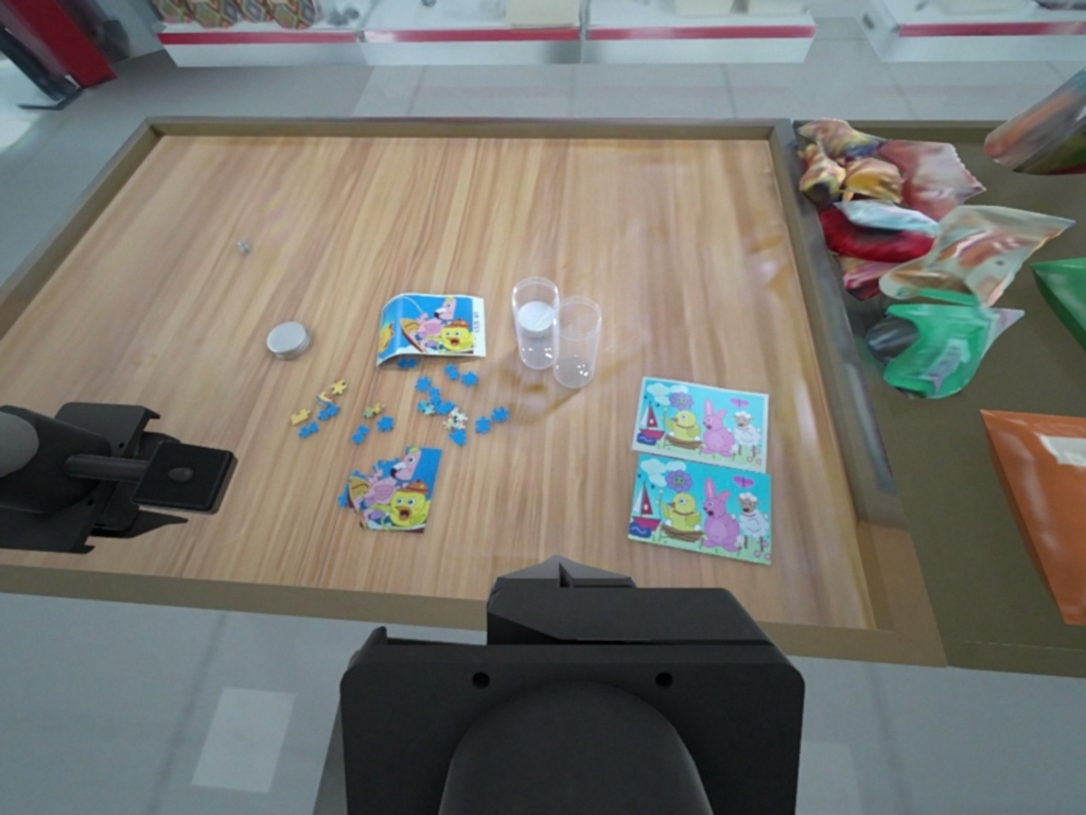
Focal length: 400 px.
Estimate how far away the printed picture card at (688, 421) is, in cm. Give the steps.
Actual size ≈ 15.7 cm
Endpoints: (637, 414), (766, 433)
Size in pixels = sqrt((766 - 637)^2 + (433 - 414)^2) = 130 px
Distance = focal length * actual size / size in pixels = 400 * 15.7 / 130 = 48.3 cm
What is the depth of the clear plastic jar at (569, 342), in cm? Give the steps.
Actual size ≈ 5.2 cm
Endpoints: (552, 342), (599, 342)
Size in pixels = 599 - 552 = 47 px
Distance = focal length * actual size / size in pixels = 400 * 5.2 / 47 = 44.3 cm
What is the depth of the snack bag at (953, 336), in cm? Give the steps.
Actual size ≈ 11.4 cm
Endpoints: (953, 393), (954, 305)
Size in pixels = sqrt((954 - 953)^2 + (393 - 305)^2) = 88 px
Distance = focal length * actual size / size in pixels = 400 * 11.4 / 88 = 51.8 cm
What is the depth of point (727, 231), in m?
0.64
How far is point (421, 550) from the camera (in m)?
0.44
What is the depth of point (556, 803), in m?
0.06
